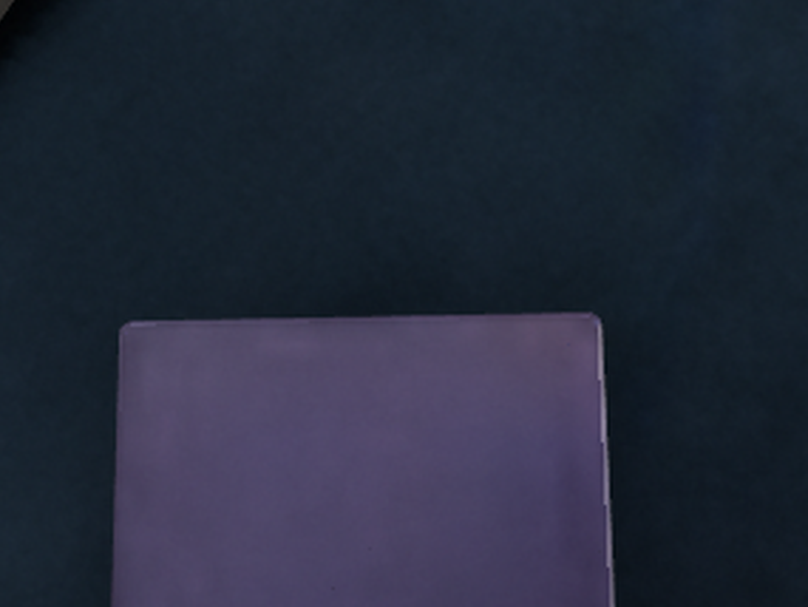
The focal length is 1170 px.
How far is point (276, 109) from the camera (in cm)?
18.4
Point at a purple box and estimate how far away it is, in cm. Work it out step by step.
Pixel: (279, 594)
Endpoints: (113, 575), (611, 566)
Size in pixels = sqrt((611 - 113)^2 + (575 - 566)^2) = 498 px
Actual size: about 5.0 cm
Depth = focal length * actual size / size in pixels = 1170 * 5.0 / 498 = 11.7 cm
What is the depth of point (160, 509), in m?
0.119
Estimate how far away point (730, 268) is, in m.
0.177
